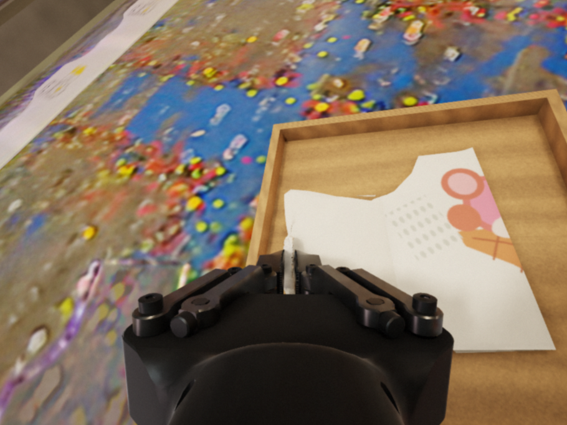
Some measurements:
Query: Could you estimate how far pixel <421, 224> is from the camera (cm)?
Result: 21.1
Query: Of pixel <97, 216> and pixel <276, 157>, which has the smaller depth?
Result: pixel <276, 157>
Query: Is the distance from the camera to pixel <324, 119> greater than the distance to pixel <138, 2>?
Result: no
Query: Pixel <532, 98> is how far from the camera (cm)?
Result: 22.5
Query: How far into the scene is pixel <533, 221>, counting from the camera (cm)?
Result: 19.6
